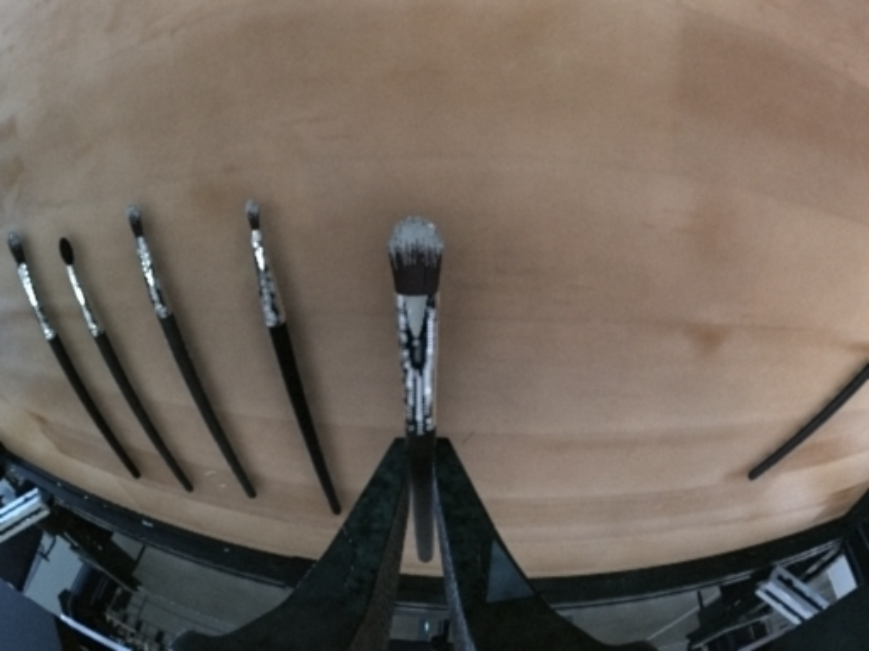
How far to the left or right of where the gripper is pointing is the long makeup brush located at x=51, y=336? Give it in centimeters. Left by 17.4 cm.
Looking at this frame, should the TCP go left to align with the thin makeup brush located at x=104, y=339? Yes.
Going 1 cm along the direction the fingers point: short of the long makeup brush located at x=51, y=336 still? Yes.
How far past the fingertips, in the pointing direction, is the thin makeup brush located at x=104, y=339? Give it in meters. 0.027 m.
